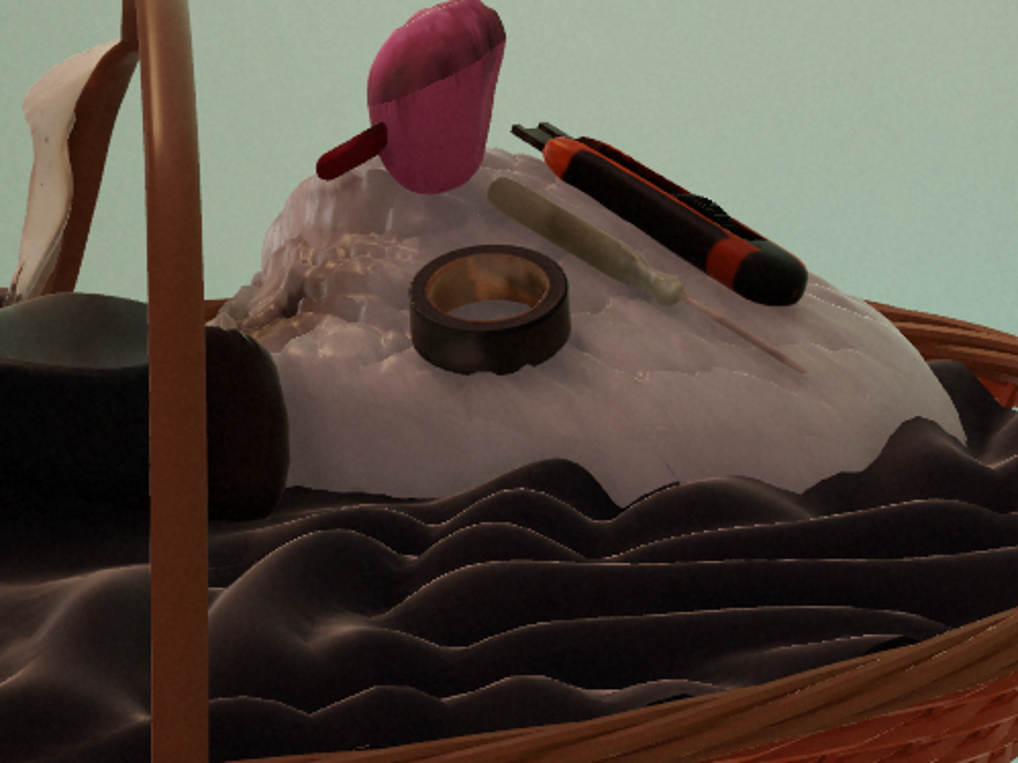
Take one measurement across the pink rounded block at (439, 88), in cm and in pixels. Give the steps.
Real span: about 7.1 cm
Opposite edges: (391, 175), (486, 6)
Apparent span = sqrt((486 - 391)^2 + (175 - 6)^2) = 194 px
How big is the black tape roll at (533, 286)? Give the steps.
Real span: about 5.4 cm
Opposite edges: (410, 310), (568, 310)
Apparent span = 568 - 410 = 158 px
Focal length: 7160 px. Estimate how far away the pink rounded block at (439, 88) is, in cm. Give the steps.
Depth = focal length * real span / apparent span = 7160 * 7.1 / 194 = 262.0 cm
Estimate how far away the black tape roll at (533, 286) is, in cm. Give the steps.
Depth = focal length * real span / apparent span = 7160 * 5.4 / 158 = 244.7 cm
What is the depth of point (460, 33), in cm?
250.0
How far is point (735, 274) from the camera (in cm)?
247.5
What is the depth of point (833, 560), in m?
2.274
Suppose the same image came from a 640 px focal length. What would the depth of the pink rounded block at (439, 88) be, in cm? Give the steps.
Depth = focal length * real span / apparent span = 640 * 7.1 / 194 = 23.4 cm
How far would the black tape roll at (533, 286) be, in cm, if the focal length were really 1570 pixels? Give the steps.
Depth = focal length * real span / apparent span = 1570 * 5.4 / 158 = 53.7 cm
